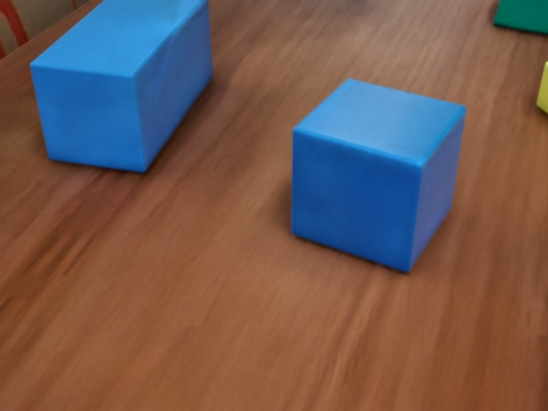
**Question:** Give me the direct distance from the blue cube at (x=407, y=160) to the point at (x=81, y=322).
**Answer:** Roughly 7.5 cm.

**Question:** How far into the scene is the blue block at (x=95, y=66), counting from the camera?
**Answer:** Roughly 20.0 cm.

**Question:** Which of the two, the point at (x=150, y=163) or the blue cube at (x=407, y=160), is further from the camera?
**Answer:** The point at (x=150, y=163).

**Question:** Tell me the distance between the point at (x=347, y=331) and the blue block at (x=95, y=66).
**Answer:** Roughly 9.2 cm.

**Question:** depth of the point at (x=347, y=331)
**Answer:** Roughly 16.5 cm.

